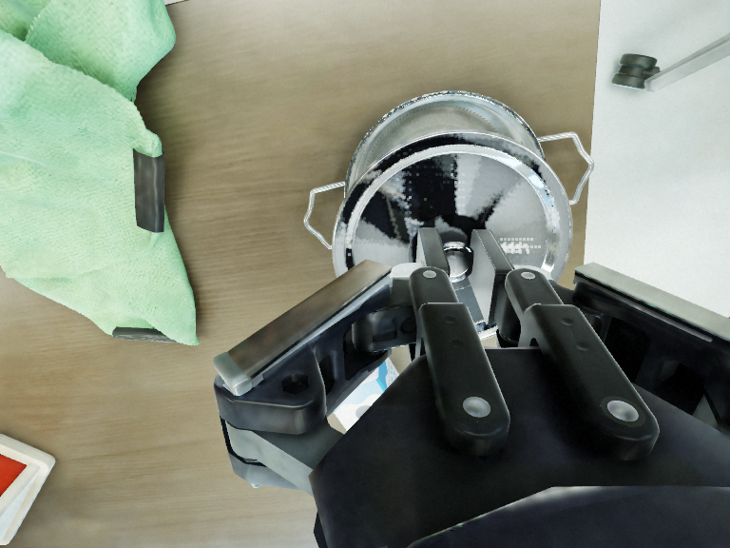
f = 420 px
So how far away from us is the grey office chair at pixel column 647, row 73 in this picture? Approximately 78.0 cm.
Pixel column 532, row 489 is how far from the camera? Looks like 6.7 cm.
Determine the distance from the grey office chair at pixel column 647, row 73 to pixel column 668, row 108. About 13.1 cm.
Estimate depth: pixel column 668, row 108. Estimated at 86.0 cm.
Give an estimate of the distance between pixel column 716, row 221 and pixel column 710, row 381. My estimate is 114.7 cm.
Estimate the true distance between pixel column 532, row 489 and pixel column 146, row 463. Approximately 38.1 cm.
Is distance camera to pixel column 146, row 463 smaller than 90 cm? Yes
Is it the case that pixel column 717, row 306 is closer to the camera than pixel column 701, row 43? No
